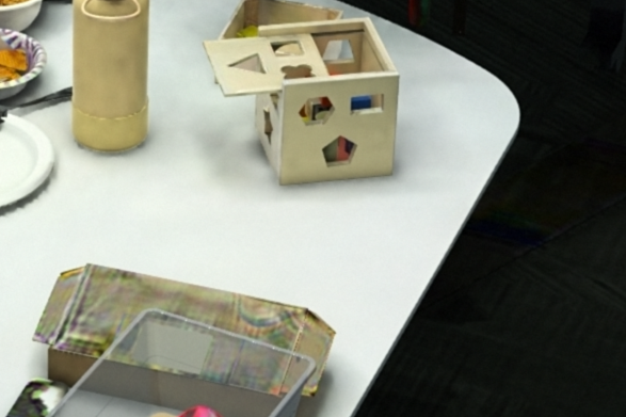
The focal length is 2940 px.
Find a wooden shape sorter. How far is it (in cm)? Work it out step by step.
Position in the image: (285, 153)
Endpoints: (297, 22), (312, 182)
Apparent span = √((312 − 297)² + (182 − 22)²) = 161 px
True span ≈ 19.6 cm
Depth = focal length × true span ÷ apparent span = 2940 × 19.6 ÷ 161 = 357.9 cm
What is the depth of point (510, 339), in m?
4.50
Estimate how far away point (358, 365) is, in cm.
319.1
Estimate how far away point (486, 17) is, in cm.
536.6
